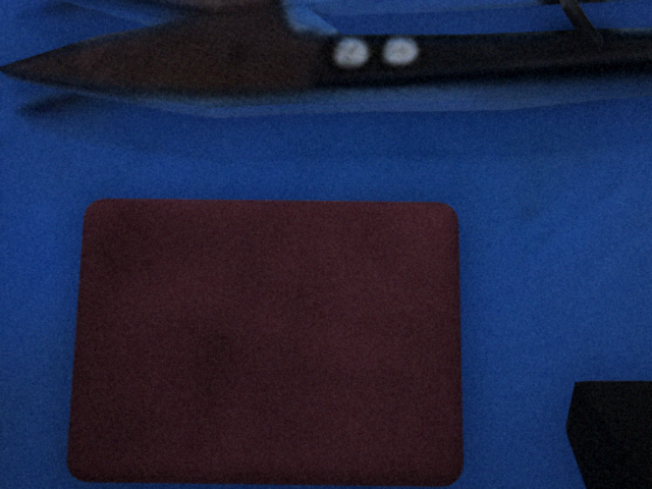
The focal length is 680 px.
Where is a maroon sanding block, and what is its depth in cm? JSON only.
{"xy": [245, 348], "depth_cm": 8.9}
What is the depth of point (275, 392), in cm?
8.8
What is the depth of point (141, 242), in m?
0.091
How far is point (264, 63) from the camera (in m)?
0.103
